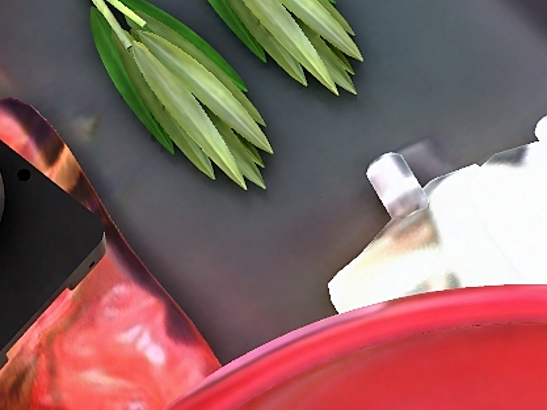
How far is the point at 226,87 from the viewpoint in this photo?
493 millimetres

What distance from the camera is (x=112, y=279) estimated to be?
17.75 inches

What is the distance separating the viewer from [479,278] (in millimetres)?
455

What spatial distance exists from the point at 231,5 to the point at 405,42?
0.08 m

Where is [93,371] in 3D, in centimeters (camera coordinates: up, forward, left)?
(-6.3, 42.8, 6.8)

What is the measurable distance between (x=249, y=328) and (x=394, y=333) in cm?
13.7

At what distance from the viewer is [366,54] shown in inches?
20.04

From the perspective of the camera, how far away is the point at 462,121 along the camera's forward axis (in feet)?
1.64

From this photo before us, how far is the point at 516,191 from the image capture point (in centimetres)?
47.1

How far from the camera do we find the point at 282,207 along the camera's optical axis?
1.571 ft

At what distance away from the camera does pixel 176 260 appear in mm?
467

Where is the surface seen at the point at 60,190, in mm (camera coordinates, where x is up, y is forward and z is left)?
(4, 327, 61)

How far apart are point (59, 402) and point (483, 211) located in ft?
0.60

